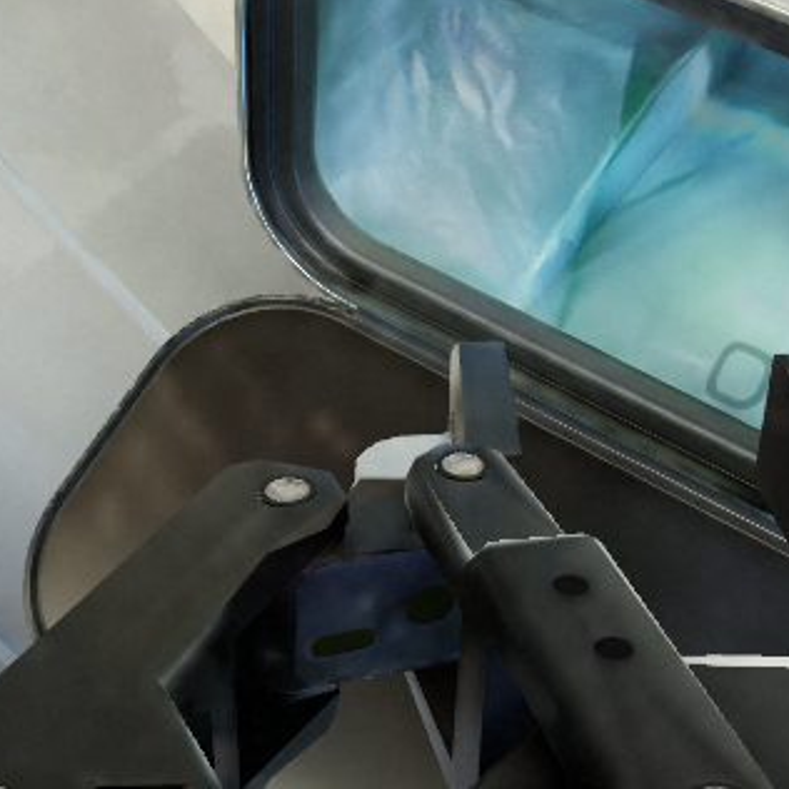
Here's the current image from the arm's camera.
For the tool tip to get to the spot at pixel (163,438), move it 0.09 m to the left, 0.06 m down and 0.11 m forward.
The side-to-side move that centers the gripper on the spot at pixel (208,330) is 0.08 m to the left.
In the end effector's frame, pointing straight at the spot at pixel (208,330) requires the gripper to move down.
